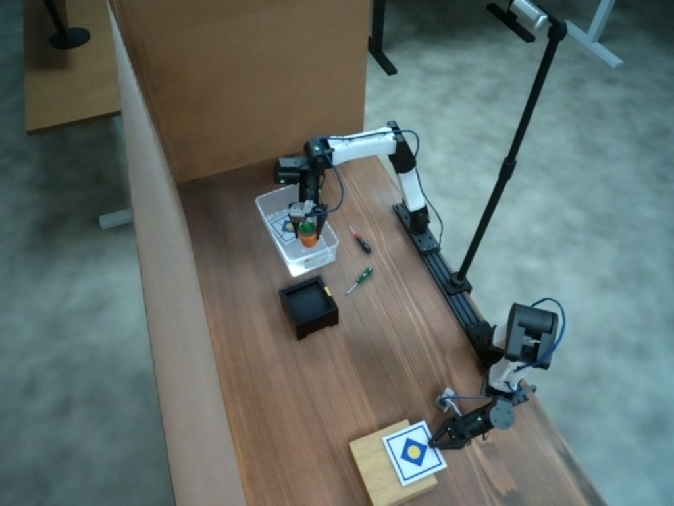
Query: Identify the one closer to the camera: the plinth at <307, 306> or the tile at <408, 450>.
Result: In this photo, of the plinth at <307, 306> and the tile at <408, 450>, the one closer to the camera is the tile.
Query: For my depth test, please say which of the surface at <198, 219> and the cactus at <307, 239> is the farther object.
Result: Between the cactus at <307, 239> and the surface at <198, 219>, the one that lies farther from the camera is the surface at <198, 219>.
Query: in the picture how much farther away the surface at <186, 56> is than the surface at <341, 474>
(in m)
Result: How much farther the surface at <186, 56> is than the surface at <341, 474> from the camera: 0.28 m.
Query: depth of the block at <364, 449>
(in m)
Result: The z-distance from the camera to the block at <364, 449> is 1.22 m.
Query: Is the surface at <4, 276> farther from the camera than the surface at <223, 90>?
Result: yes
